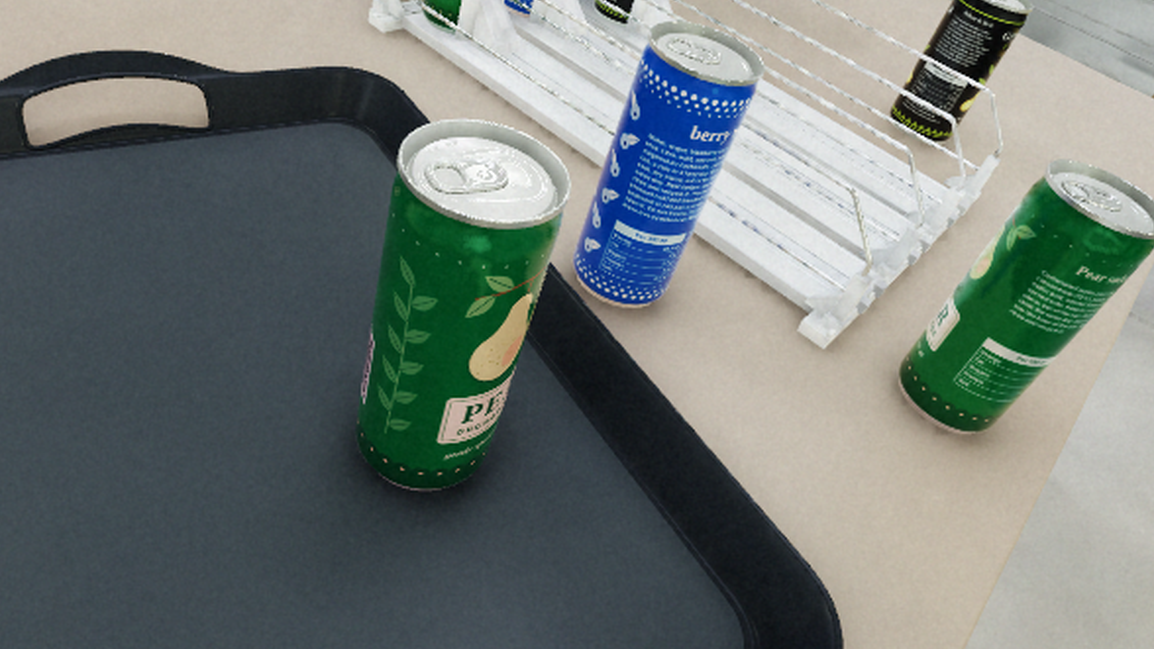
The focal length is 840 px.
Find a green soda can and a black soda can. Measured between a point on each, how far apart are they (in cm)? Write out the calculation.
Green soda can: pixel (470, 273), depth ≈ 23.8 cm
Black soda can: pixel (984, 24), depth ≈ 60.0 cm
Difference across the image ≈ 37.5 cm
Depth difference = 60.0 - 23.8 = 36.2 cm
Straight-line distance = √(difference across the image² + depth difference²) = √(37.5² + 36.2²) = 52.1 cm
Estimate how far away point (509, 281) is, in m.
0.24
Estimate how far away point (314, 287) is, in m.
0.38
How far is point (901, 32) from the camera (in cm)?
86.1
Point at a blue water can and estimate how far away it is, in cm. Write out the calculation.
Position in the image: (654, 149)
Edge pixels: (602, 301), (716, 29)
Size in pixels = √((716 - 602)² + (301 - 29)²) = 295 px
Real size ≈ 13.9 cm
Distance = focal length × real size / size in pixels = 840 × 13.9 / 295 = 39.6 cm
